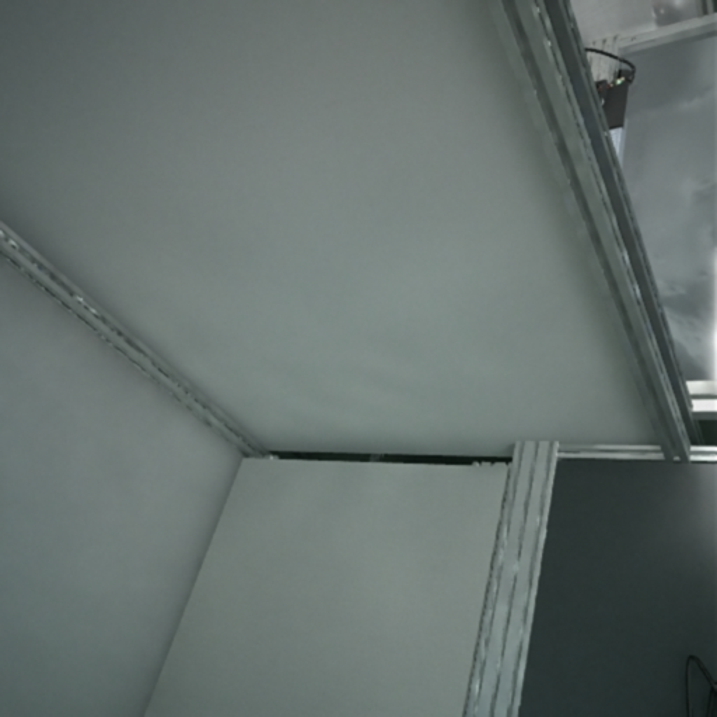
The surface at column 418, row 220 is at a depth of 1.05m.
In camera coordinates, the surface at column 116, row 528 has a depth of 1.58m.
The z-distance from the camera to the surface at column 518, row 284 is 1.10m.
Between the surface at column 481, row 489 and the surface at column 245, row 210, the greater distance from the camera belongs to the surface at column 481, row 489.
